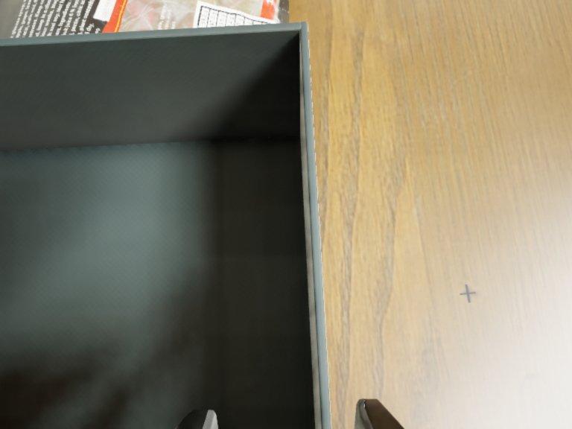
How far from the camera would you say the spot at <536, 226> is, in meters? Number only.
0.198
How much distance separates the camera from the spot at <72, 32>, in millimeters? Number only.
206
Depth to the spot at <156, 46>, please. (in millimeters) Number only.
139
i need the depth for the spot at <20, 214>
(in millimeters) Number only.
203
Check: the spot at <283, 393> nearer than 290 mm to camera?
Yes.
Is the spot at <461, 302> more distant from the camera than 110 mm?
Yes.
